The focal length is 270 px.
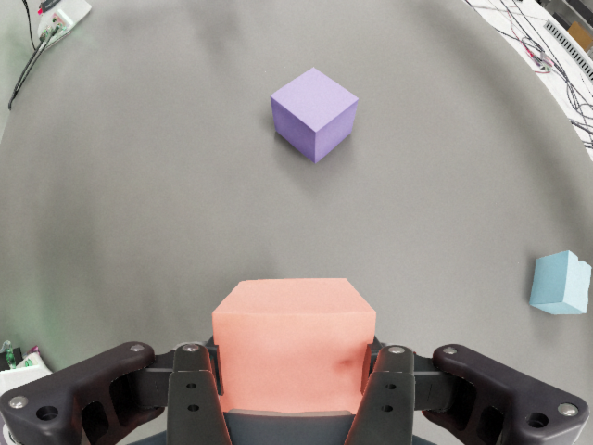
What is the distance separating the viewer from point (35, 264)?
0.26 m

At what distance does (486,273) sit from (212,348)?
0.944ft

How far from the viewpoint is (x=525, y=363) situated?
8.09 inches

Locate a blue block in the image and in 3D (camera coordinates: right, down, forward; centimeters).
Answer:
(558, 288), at (28.7, 7.3, 18.4)

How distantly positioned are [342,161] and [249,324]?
0.23m

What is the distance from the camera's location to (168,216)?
0.884ft

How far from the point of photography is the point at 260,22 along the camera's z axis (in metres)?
0.36

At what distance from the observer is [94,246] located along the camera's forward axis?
0.863ft

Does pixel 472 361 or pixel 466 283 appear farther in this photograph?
pixel 466 283

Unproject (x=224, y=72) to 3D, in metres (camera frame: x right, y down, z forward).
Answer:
(-0.101, -0.211, 0.325)

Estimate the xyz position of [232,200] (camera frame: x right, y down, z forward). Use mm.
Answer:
(-67, -23, 271)

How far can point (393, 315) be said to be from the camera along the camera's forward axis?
235 mm

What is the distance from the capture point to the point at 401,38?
1.120 feet

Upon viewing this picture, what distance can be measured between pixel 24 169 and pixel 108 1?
2.035ft

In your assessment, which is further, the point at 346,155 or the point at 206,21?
the point at 206,21

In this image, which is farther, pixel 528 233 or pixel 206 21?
pixel 206 21

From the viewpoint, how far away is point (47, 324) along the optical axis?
0.23m

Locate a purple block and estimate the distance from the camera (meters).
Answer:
(313, 114), 0.229 meters

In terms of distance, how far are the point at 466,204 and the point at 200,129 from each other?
329mm
